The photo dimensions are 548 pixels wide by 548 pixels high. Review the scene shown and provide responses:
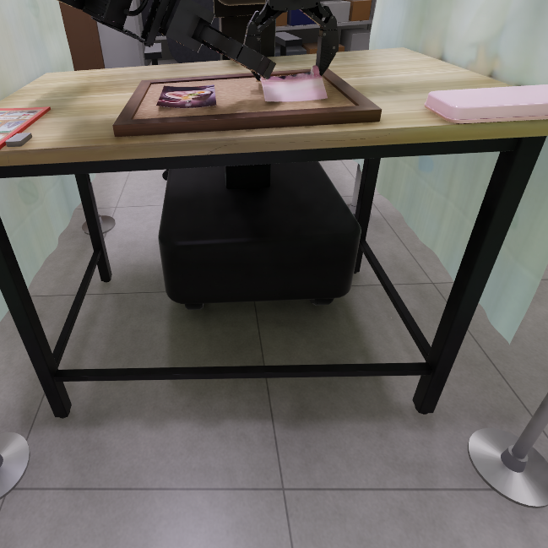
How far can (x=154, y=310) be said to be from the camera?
4.130ft

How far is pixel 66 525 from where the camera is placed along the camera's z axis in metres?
0.82

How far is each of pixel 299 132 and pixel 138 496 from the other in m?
0.82

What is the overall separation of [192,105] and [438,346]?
2.370ft

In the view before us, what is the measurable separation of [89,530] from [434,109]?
3.273 feet

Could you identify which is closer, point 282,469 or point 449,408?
point 282,469

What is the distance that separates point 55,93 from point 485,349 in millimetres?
1311

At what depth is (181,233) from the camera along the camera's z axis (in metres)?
1.06

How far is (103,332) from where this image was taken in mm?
1171

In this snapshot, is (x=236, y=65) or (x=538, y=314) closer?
(x=236, y=65)

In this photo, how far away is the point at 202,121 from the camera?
523mm

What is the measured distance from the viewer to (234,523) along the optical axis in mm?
877

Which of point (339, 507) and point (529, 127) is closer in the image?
point (529, 127)

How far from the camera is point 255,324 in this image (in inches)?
49.55

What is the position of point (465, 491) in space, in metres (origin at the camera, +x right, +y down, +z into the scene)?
(0.348, 0.408, 0.993)

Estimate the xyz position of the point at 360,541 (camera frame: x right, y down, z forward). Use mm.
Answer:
(127, 476, 895)

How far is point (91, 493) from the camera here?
865mm

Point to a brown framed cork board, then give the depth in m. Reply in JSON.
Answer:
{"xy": [236, 104], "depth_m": 0.595}
